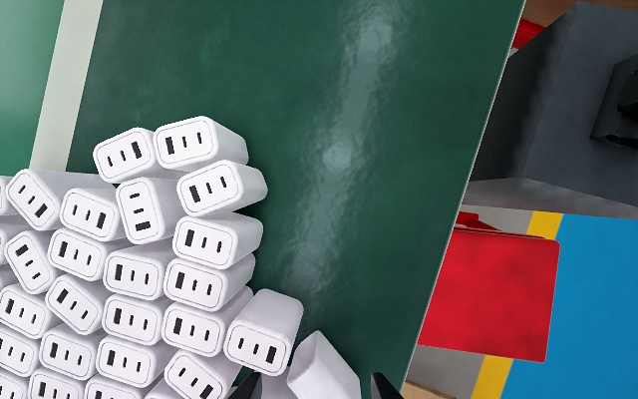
I need to know: is pixel (488, 293) nearer the camera than pixel (122, 322) is? (yes/no)
Answer: No
Pixel (126, 206): more than 40 cm from the lens or not? (yes/no)
Answer: No
the depth at pixel (110, 393)? Answer in a sentence.
Answer: Seen from the camera, pixel (110, 393) lies at a depth of 15.9 cm.
For this photo, is pixel (499, 291) or pixel (41, 343) closer to the camera? Answer in a sentence.
Answer: When pixel (499, 291) and pixel (41, 343) are compared by distance to the camera, the closer is pixel (41, 343).
Based on this photo, what's the distance between pixel (110, 393) and pixel (488, 293)? Answer in a sentence.
Answer: The Euclidean distance from pixel (110, 393) to pixel (488, 293) measures 57.1 cm.
Pixel (64, 355) is how far from the camera? Answer in a sentence.
Answer: From where the picture was taken, pixel (64, 355) is about 16.1 cm away.
